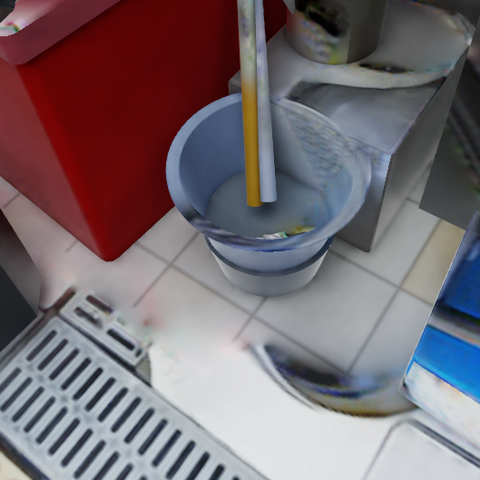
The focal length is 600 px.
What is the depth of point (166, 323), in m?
1.078
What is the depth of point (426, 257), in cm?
113.4
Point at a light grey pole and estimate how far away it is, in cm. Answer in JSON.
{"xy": [263, 100], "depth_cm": 98.0}
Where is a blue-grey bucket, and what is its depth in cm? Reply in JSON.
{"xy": [214, 202], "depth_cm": 109.5}
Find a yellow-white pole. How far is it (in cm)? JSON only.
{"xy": [250, 139], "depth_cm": 99.3}
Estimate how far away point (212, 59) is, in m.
1.085
